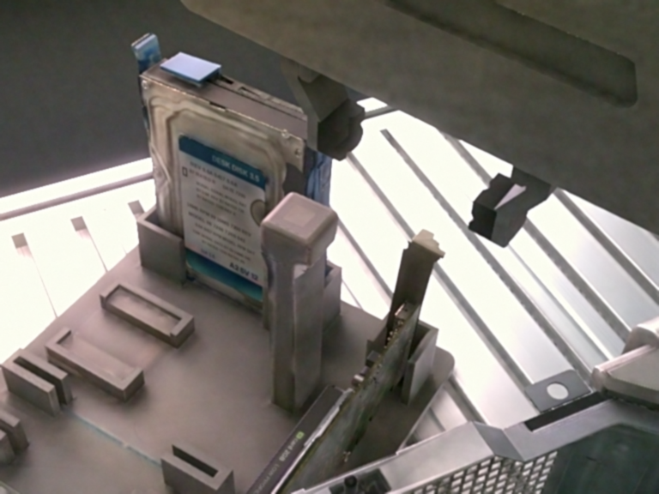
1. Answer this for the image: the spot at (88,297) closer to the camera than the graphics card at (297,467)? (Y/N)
N
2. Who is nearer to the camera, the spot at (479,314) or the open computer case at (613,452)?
open computer case at (613,452)
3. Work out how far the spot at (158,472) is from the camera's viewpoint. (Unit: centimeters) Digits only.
51.9
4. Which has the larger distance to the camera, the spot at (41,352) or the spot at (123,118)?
spot at (123,118)
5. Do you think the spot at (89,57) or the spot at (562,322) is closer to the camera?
spot at (562,322)
